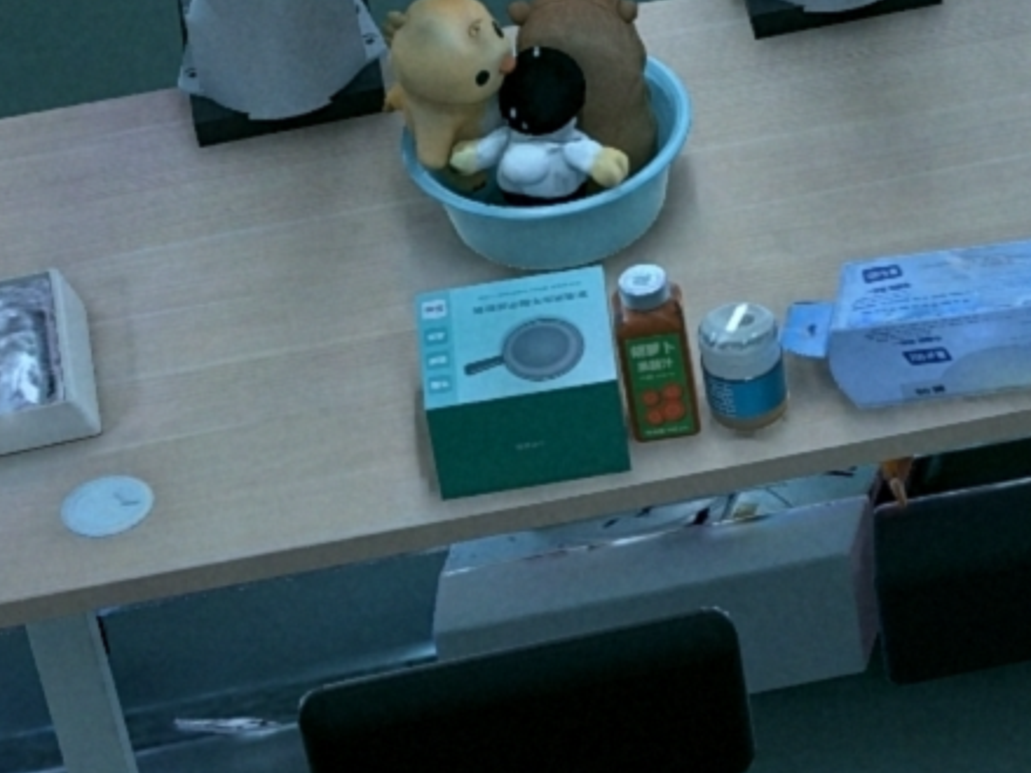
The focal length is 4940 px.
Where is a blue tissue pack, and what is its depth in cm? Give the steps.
Location: (945, 326)
Edge pixels: (922, 253), (939, 400)
Span in the image = sqrt((939 - 922)^2 + (400 - 253)^2) = 148 px
Physical span ≈ 11.9 cm
Distance = focal length * physical span / span in the image = 4940 * 11.9 / 148 = 397.2 cm
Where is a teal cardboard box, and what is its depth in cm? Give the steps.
Location: (554, 422)
Edge pixels: (505, 281), (537, 484)
Span in the image = sqrt((537 - 505)^2 + (484 - 281)^2) = 206 px
Physical span ≈ 17.4 cm
Distance = focal length * physical span / span in the image = 4940 * 17.4 / 206 = 417.3 cm
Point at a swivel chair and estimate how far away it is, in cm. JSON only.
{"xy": [673, 696], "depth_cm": 351.5}
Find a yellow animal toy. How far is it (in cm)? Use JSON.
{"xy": [444, 106], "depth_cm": 409.7}
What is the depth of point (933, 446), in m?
3.948
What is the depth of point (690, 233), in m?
4.172
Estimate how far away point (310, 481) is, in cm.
397.9
